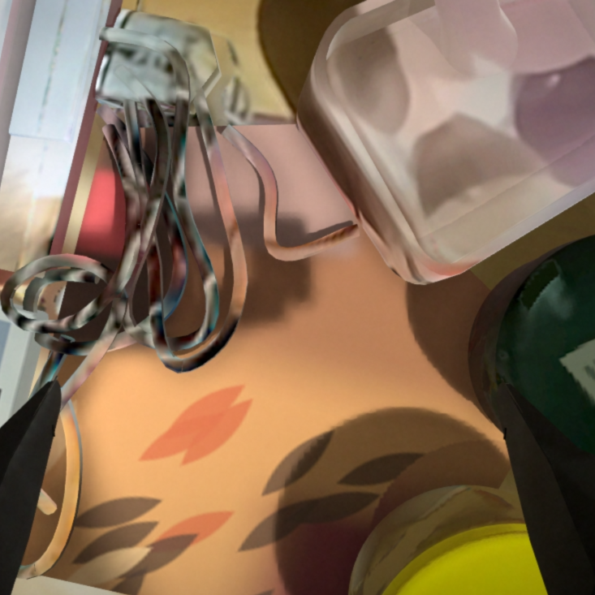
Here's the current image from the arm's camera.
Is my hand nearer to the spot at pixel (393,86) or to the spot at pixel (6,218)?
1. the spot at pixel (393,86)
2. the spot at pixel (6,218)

1.

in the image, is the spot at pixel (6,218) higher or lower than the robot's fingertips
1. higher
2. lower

1.

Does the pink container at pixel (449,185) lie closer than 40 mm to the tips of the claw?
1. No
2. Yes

1.

